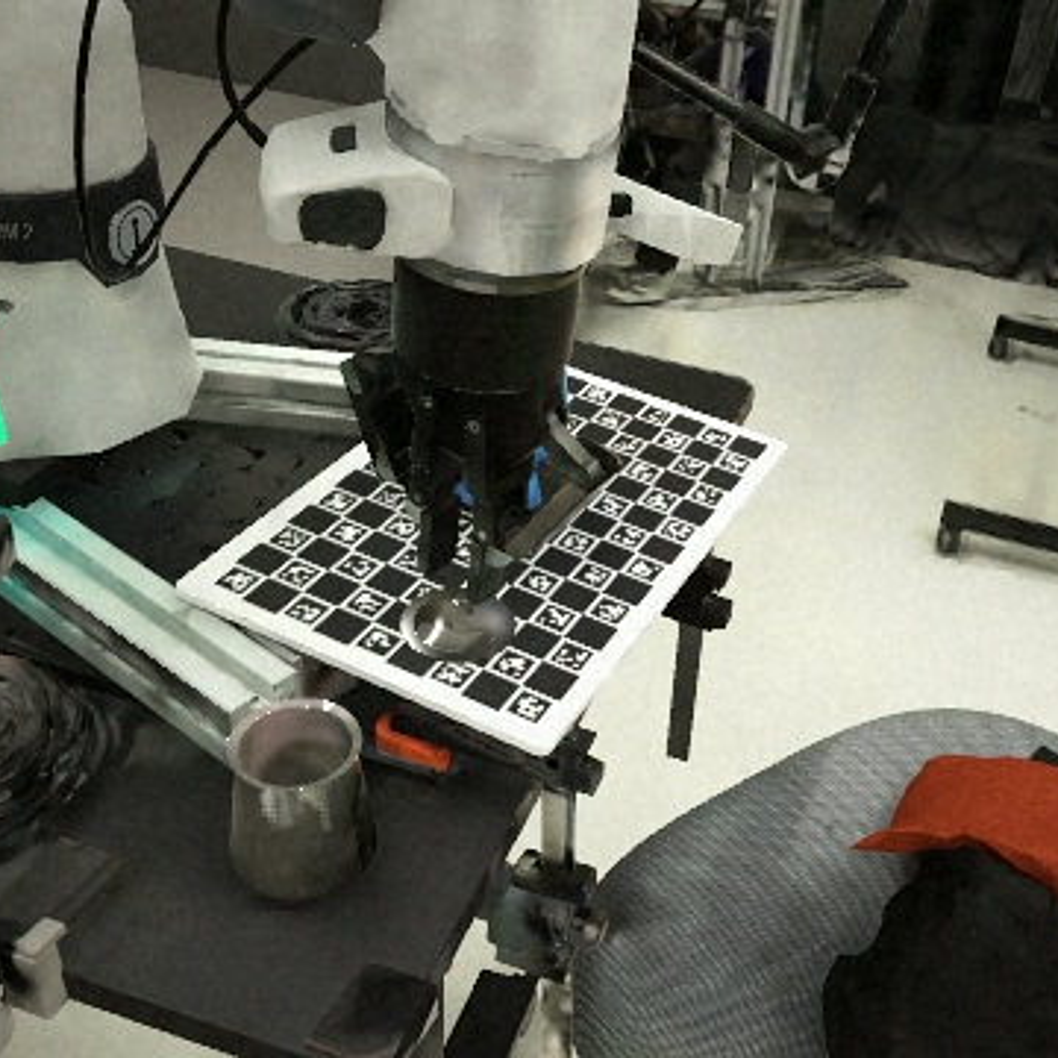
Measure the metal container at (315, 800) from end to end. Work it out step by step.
Real size ≈ 8.5 cm
Edges: (298, 699), (304, 901)
Apparent size = √((304 - 298)² + (901 - 699)²) = 202 px
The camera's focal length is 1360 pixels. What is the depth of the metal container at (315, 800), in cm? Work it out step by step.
Depth = focal length × real size / apparent size = 1360 × 8.5 / 202 = 57.2 cm
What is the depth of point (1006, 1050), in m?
0.719
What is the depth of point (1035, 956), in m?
0.709
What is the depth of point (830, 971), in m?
0.829
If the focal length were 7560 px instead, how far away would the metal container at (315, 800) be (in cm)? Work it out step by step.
Depth = focal length × real size / apparent size = 7560 × 8.5 / 202 = 318.1 cm
